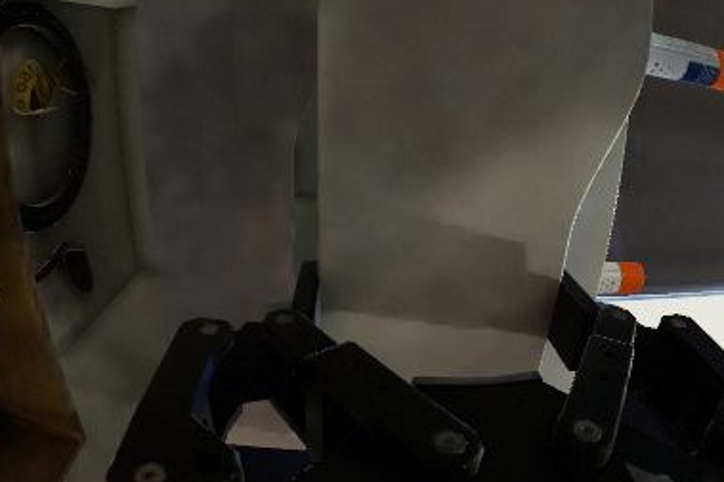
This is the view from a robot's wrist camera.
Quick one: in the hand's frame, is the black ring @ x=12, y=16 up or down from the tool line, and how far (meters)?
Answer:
0.129 meters up
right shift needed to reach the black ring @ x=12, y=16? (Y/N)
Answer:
N
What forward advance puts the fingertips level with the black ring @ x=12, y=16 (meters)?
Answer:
0.115 meters
